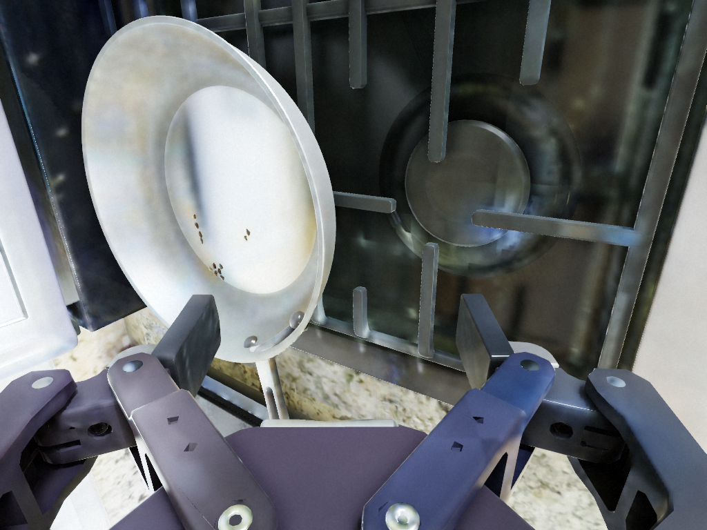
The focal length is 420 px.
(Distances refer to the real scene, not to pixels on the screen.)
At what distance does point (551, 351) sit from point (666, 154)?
16.3 centimetres

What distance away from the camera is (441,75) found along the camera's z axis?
24.9 centimetres

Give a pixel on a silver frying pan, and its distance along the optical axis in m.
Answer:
[226,193], 0.376 m

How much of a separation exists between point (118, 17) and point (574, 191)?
0.43m

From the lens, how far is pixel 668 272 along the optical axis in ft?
0.75

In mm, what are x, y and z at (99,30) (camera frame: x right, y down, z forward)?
(-247, -228, 412)

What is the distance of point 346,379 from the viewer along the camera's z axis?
417 mm

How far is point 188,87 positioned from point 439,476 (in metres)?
0.37

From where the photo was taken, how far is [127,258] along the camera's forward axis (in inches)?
16.44

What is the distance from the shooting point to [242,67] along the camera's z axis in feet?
1.01

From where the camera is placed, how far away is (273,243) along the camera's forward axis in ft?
1.20

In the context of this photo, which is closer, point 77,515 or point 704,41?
point 704,41

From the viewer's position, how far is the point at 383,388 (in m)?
0.40

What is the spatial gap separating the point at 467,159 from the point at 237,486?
260 mm

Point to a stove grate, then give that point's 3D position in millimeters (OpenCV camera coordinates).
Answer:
(666, 137), at (151, -61, 204)

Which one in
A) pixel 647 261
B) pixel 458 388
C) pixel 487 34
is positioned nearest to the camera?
pixel 647 261

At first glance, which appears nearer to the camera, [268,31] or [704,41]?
[704,41]

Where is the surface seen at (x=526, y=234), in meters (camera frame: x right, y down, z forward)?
(0.119, -0.021, 0.291)

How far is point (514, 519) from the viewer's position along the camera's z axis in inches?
2.82
